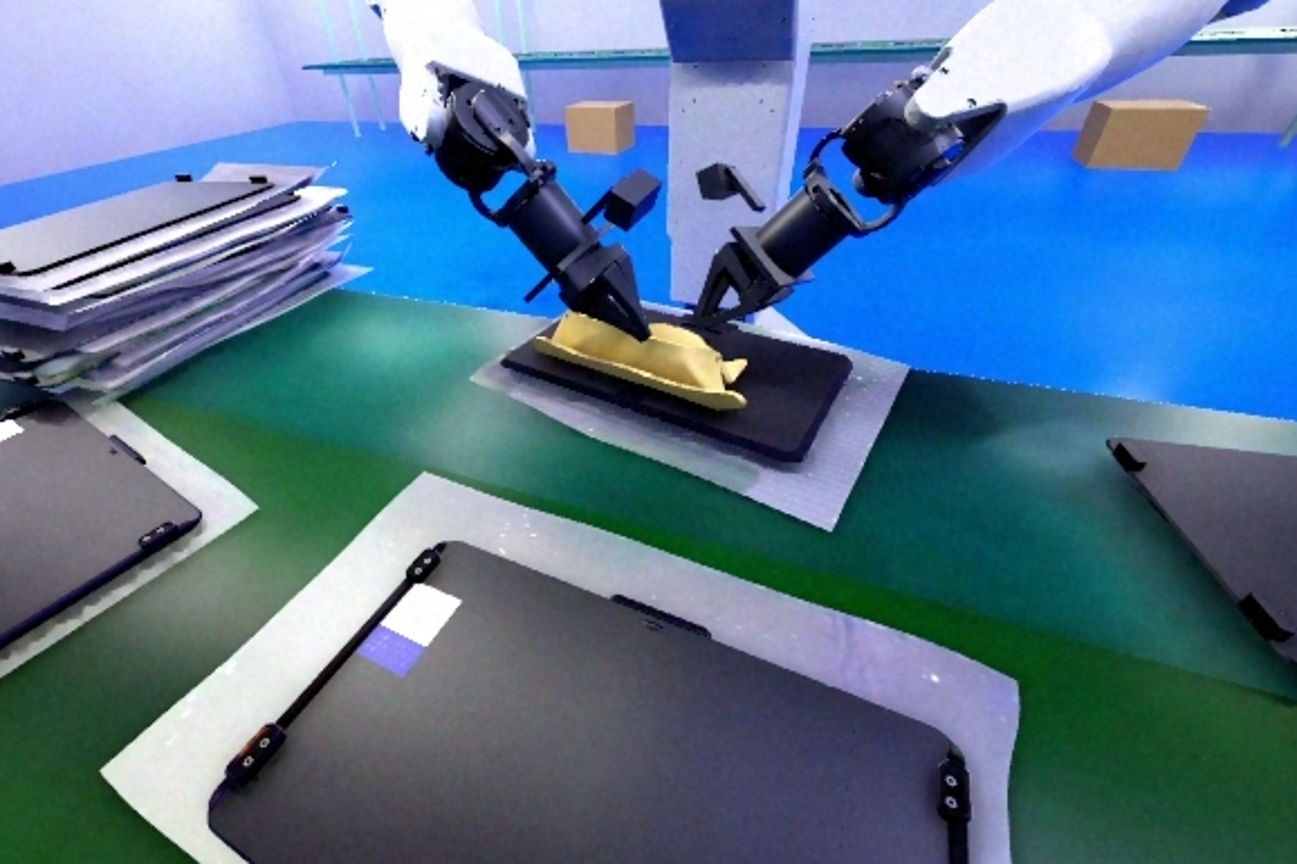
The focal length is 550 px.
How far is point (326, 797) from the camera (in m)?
0.276
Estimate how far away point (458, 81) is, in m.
0.480
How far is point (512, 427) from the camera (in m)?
0.537
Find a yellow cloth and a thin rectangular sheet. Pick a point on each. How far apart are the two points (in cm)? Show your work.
Yellow cloth: pixel (651, 360), depth ≈ 52.9 cm
Thin rectangular sheet: pixel (853, 411), depth ≈ 52.5 cm
Difference across the image ≈ 20.0 cm
Depth difference = 52.9 - 52.5 = 0.4 cm
Distance = sqrt(difference across the image^2 + depth difference^2) = sqrt(20.0^2 + 0.4^2) = 20.0 cm
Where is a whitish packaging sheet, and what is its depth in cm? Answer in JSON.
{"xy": [339, 274], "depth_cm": 88.2}
